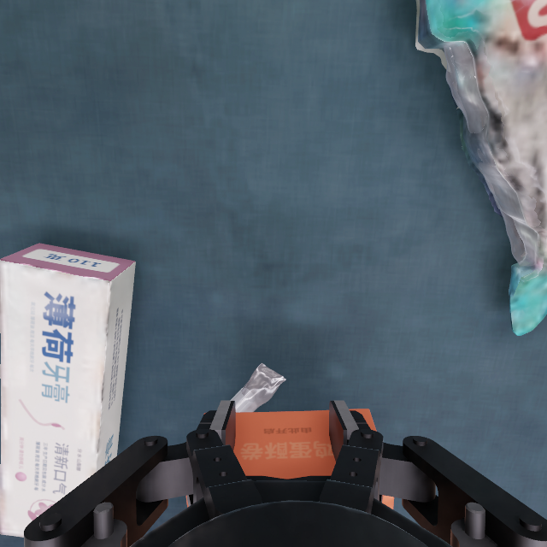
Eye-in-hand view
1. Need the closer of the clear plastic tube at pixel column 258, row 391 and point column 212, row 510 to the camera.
point column 212, row 510
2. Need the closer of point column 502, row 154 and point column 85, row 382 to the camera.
point column 502, row 154
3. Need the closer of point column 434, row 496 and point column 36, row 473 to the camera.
point column 434, row 496
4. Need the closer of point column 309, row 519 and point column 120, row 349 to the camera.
point column 309, row 519
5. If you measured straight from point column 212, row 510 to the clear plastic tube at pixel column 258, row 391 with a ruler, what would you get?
approx. 6.7 inches
